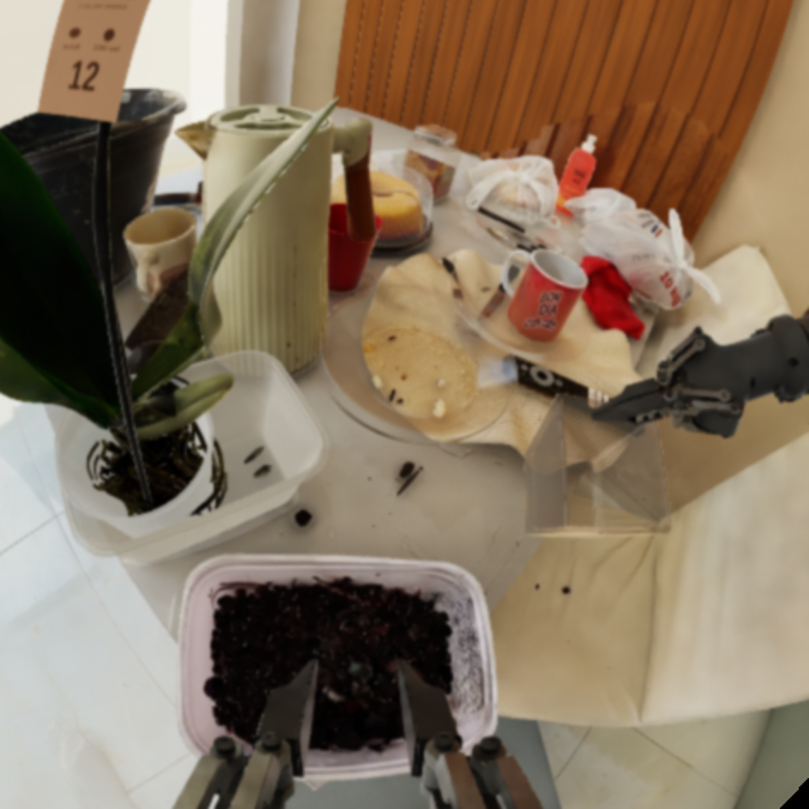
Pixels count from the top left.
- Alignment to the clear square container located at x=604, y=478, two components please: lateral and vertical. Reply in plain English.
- About 223 mm to the right and 45 mm up.
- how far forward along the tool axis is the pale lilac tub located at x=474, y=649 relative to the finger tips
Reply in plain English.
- It's 94 mm.
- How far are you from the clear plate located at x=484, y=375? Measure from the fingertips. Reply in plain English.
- That's about 373 mm.
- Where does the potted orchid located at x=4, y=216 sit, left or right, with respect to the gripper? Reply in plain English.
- Looks like left.
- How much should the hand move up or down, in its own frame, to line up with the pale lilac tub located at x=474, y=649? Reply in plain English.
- For the arm to point straight at the pale lilac tub located at x=474, y=649, its up/down shift in the gripper frame is 57 mm down.
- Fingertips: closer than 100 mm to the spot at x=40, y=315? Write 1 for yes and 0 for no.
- 0
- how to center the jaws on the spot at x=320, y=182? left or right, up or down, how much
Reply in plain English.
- Correction is 29 mm to the left and 290 mm up.
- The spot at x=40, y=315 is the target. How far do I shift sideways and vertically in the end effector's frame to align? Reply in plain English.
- To line the gripper up with the spot at x=40, y=315 in its own frame, it should move 199 mm to the left and 164 mm up.
